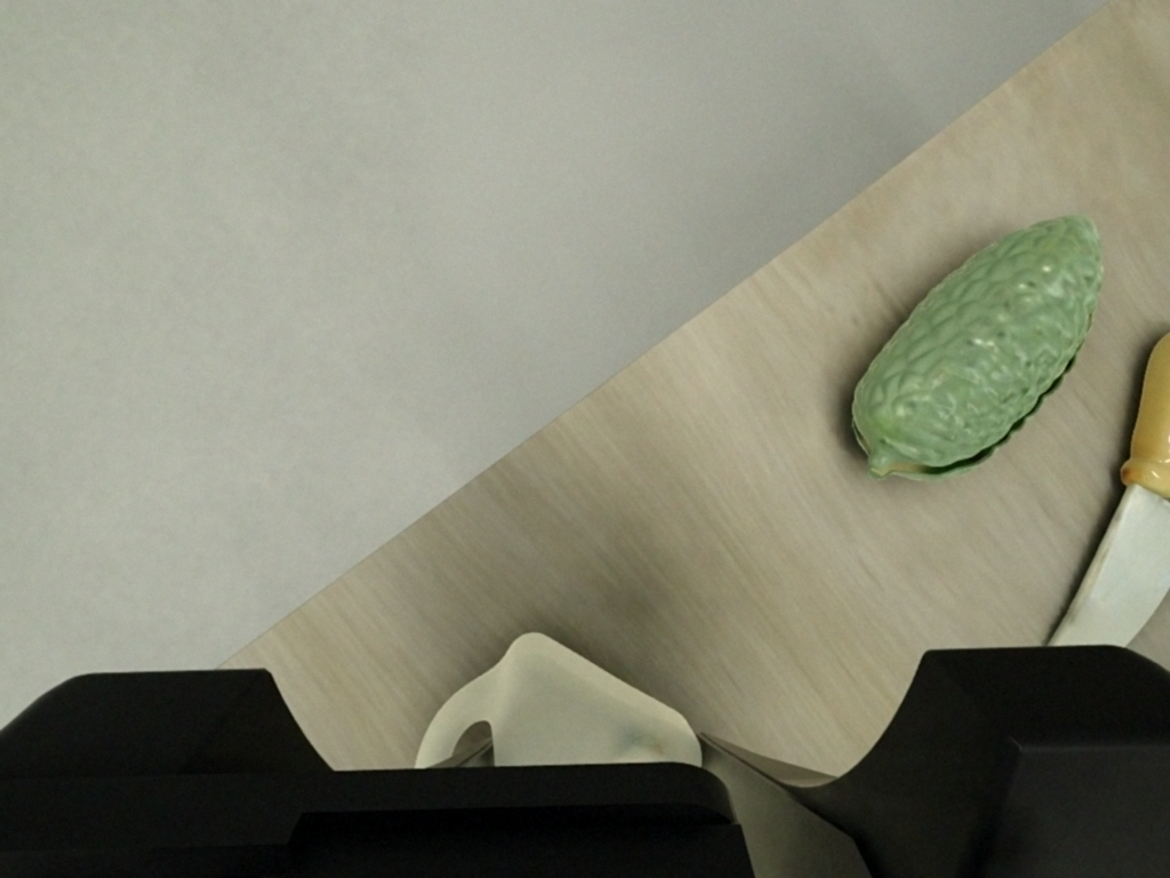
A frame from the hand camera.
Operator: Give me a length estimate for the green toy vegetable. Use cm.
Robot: 9 cm
